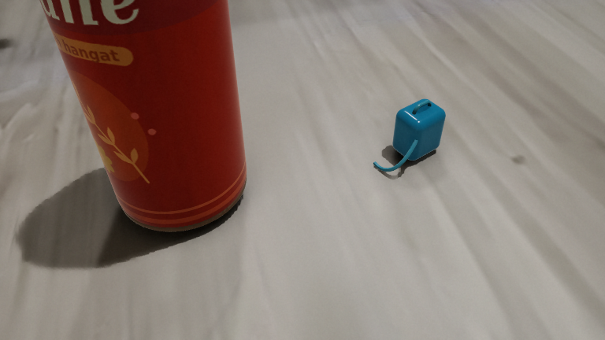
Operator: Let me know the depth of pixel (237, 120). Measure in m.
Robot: approx. 0.19 metres
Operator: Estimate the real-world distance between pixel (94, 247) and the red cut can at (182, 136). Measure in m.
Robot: approx. 0.07 metres
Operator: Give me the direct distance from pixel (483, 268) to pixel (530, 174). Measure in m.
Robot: approx. 0.06 metres
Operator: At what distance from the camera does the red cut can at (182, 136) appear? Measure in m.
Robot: approx. 0.17 metres
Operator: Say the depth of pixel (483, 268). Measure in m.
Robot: approx. 0.19 metres
